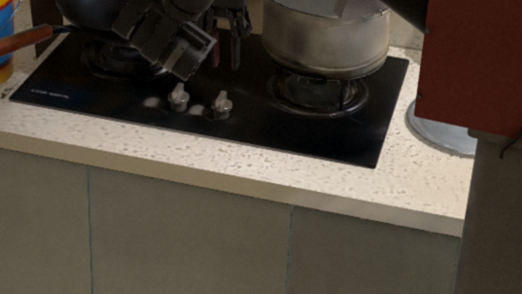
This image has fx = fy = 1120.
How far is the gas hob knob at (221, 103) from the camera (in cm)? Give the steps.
Physical size: about 5.6 cm
Opposite edges: (221, 90), (221, 119)
Size in pixels = 119 - 90 = 29 px
Distance = focal length * physical size / size in pixels = 1120 * 5.6 / 29 = 216.3 cm
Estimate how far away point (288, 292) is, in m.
2.136
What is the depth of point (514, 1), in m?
1.388
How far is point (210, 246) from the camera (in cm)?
213.3
